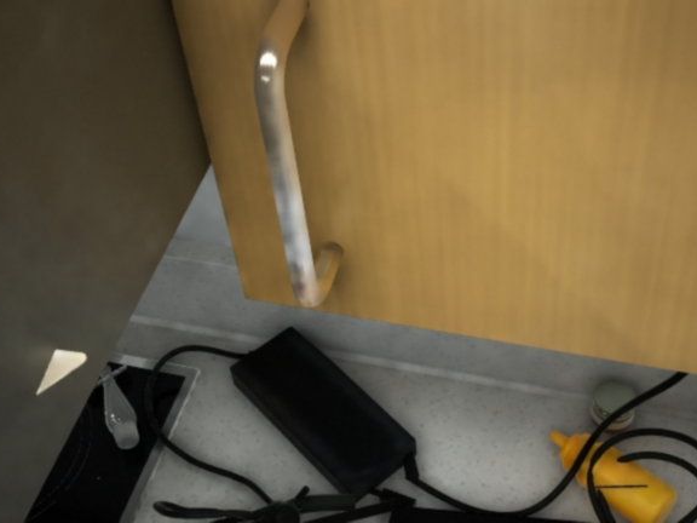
Q: Estimate the true distance between the black cable near column 176, row 450 and the yellow mustard bottle near column 657, row 492.
[1] 23.2 cm [2] 7.9 cm [3] 39.7 cm [4] 13.6 cm
A: 3
Q: Checking: how far is the spot at column 39, row 513 from my camera right now?
[1] 93.3 cm [2] 187.5 cm
A: 1
Q: The black cable near column 176, row 450 — depth?
[1] 95.5 cm [2] 61.7 cm
A: 1
Q: Work out how much farther the spot at column 419, row 381 lies from the camera than the yellow mustard bottle near column 657, row 492 does.
[1] 23.1 cm [2] 8.2 cm [3] 13.7 cm [4] 4.9 cm
A: 3
Q: Who is nearer to the camera, the spot at column 564, row 379 or the spot at column 605, row 155?
[1] the spot at column 605, row 155 [2] the spot at column 564, row 379
A: 1
Q: Tell me the distance between the camera and the spot at column 460, row 507.
[1] 126.7 cm [2] 89.7 cm
A: 2
Q: How far does the spot at column 672, row 105 lie from the point of view of this shot?
[1] 92.4 cm [2] 29.9 cm [3] 52.6 cm
A: 2
Q: Estimate the camera's range to the spot at column 293, row 19.
[1] 29.9 cm [2] 15.0 cm
A: 1
